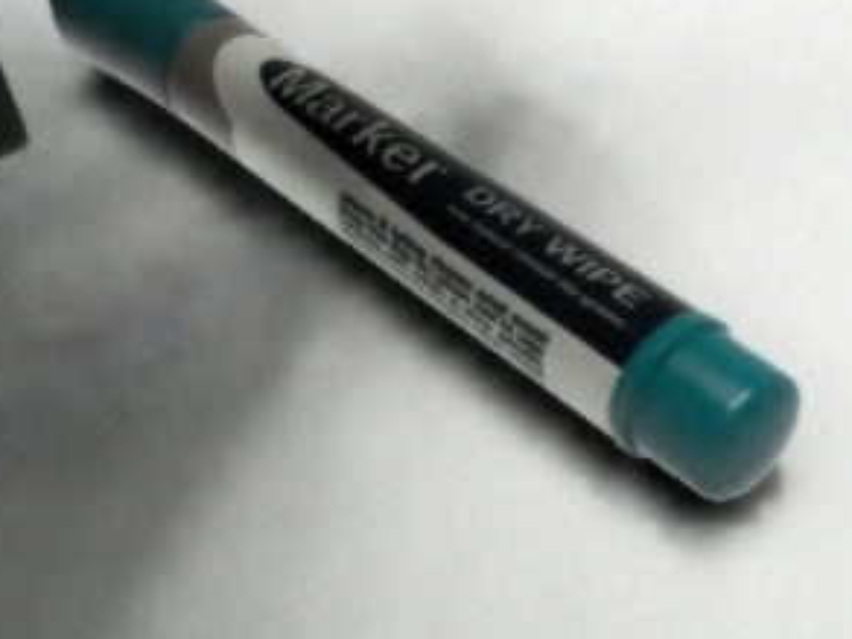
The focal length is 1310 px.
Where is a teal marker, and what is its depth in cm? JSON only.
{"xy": [217, 80], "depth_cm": 16.8}
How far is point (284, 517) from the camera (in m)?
0.137
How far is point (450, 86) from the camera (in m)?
0.189
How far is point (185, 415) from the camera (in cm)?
14.9
